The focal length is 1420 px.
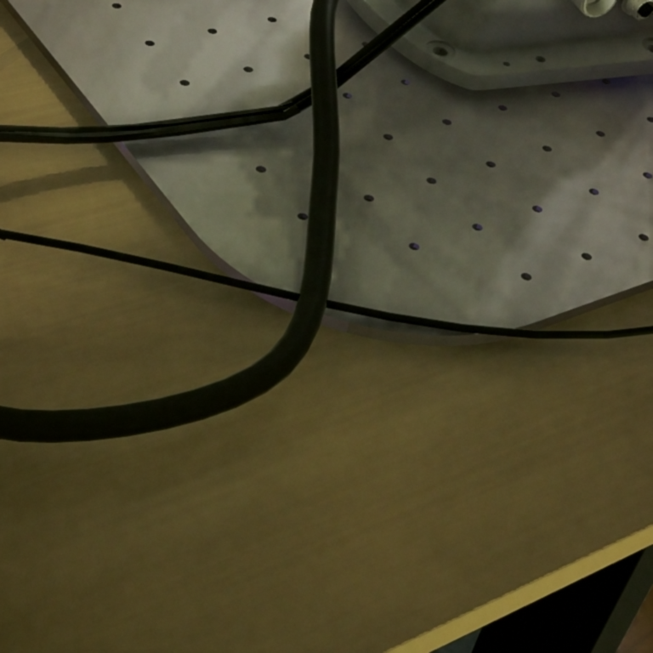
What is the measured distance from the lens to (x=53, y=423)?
53.4cm

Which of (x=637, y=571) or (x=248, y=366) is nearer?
(x=248, y=366)

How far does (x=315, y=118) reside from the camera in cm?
68.9

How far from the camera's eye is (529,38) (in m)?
0.780

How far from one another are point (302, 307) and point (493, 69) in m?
0.227

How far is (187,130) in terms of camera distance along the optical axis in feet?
2.255

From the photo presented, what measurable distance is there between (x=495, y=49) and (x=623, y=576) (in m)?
0.438

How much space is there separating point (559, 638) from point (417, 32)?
0.549m

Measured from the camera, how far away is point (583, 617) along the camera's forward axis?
1085 millimetres

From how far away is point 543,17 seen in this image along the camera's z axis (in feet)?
2.537

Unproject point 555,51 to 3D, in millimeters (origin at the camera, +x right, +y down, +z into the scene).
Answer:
(127, -152, 785)

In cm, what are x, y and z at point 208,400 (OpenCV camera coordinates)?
(-4.6, 2.9, 55.9)

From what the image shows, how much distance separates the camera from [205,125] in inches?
27.21

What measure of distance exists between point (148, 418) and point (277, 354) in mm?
65

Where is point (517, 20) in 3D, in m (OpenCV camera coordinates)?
(0.103, -0.165, 0.767)

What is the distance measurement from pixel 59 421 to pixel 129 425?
2.7 cm

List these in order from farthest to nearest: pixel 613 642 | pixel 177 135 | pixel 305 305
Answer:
pixel 613 642 > pixel 177 135 > pixel 305 305

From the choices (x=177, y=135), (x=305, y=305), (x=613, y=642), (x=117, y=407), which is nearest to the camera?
(x=117, y=407)

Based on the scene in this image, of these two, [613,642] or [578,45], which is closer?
[578,45]

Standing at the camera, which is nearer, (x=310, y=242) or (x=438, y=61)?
(x=310, y=242)

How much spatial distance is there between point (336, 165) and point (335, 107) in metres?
0.037

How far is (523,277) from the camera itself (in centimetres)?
66.6

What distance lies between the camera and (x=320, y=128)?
68.3 centimetres
